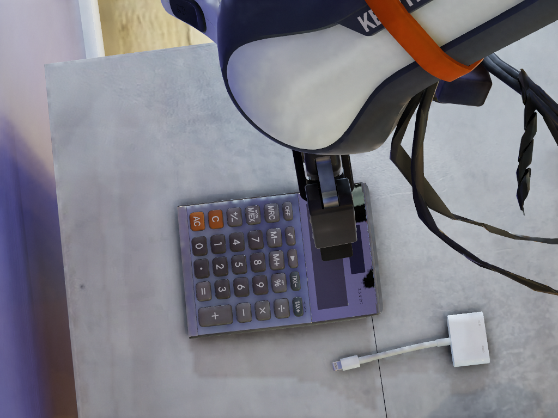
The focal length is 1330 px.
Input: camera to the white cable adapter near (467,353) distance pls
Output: 967 mm.
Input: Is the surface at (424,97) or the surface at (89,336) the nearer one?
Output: The surface at (424,97).
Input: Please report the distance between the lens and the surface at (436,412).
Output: 968 mm.
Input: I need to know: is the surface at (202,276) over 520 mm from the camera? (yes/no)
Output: Yes.
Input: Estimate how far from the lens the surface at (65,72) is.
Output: 1027 mm.
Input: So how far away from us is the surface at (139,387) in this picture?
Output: 974 mm.
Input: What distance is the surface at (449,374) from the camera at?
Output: 973 mm.
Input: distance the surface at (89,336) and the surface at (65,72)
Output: 206 mm.
